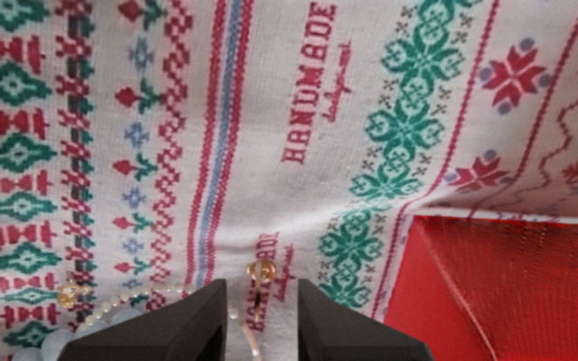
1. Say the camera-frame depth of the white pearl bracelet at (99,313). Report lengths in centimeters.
20.1 centimeters
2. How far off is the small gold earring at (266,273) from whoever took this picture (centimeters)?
21.1 centimeters
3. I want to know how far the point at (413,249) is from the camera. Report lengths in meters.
0.202 meters
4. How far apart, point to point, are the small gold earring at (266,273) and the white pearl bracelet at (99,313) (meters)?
0.051 meters
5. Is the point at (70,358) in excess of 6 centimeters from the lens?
yes
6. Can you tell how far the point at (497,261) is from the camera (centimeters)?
19.0 centimeters
